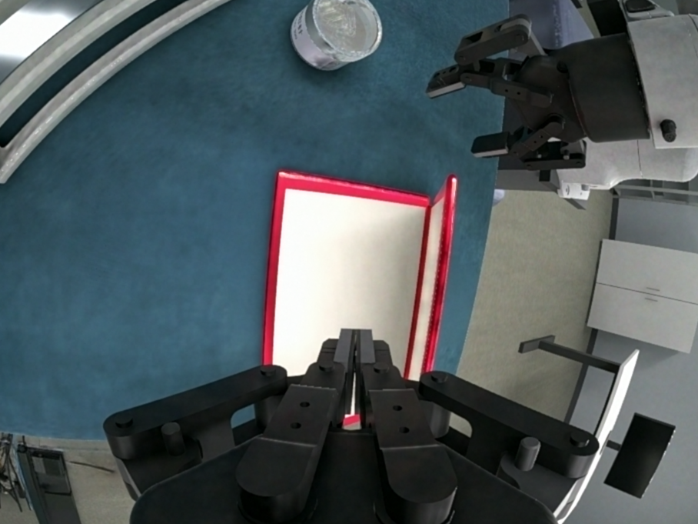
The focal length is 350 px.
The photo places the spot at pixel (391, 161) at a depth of 295 mm.
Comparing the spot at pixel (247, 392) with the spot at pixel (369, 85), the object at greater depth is the spot at pixel (369, 85).
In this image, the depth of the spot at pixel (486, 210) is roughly 386 mm.
